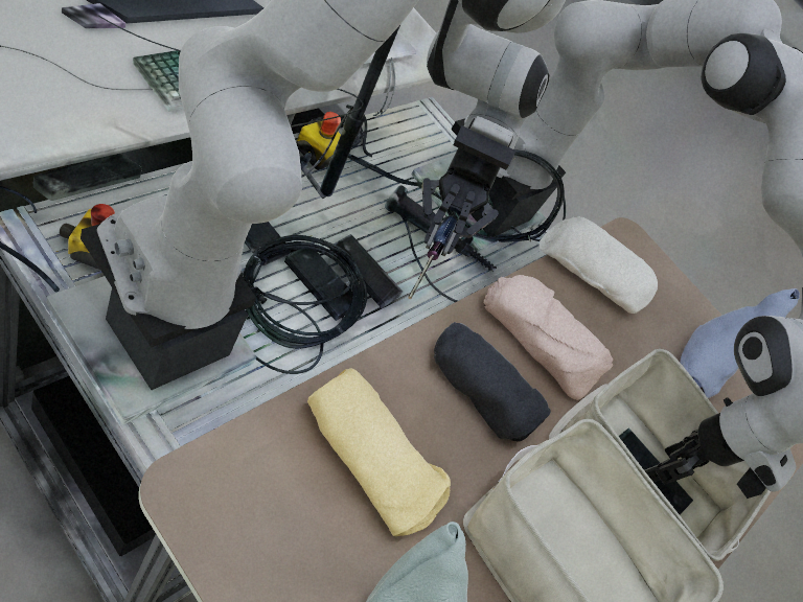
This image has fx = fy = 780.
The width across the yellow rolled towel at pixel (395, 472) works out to 0.09 metres.
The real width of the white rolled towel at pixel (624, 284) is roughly 0.09 metres.
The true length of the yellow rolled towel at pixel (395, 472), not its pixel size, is 0.24 metres.
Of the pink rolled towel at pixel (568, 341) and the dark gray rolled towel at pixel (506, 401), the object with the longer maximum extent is the pink rolled towel.
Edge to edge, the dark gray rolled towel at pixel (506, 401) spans 0.08 metres.
